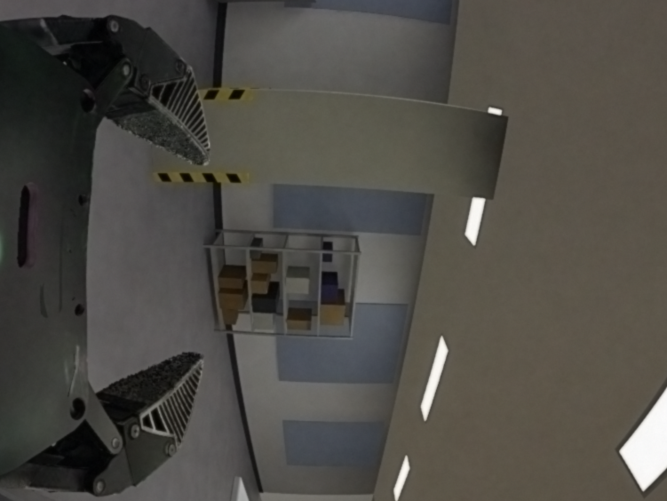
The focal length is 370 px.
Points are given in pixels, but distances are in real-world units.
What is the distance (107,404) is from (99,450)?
21mm

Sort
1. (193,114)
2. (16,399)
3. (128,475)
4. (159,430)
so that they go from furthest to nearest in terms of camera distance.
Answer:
(193,114) > (159,430) > (128,475) > (16,399)

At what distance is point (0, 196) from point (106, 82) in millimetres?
55

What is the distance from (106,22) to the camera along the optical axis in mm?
79

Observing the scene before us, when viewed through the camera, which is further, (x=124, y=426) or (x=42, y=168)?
(x=124, y=426)

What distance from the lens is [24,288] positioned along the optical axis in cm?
5.3

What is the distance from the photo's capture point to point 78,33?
7.3 cm

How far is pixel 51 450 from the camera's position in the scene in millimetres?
79

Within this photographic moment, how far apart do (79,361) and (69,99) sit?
5.7cm

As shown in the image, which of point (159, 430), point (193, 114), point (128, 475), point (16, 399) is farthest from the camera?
point (193, 114)

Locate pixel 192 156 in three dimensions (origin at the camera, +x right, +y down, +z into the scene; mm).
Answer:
(-69, -45, 166)

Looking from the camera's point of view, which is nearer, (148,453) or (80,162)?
(80,162)

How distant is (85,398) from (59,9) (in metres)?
2.039

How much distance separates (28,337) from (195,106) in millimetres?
120

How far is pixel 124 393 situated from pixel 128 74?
0.113 m

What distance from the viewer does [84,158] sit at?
68mm

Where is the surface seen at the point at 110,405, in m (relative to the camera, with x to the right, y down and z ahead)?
(-0.080, 0.054, 0.106)

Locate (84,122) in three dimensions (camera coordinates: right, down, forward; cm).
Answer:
(-5.6, -2.8, 6.7)

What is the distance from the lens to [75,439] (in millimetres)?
89

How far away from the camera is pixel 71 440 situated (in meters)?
0.092

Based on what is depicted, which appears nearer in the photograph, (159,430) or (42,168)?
(42,168)

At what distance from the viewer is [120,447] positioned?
9.2 cm

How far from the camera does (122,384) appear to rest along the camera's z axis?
0.411 ft
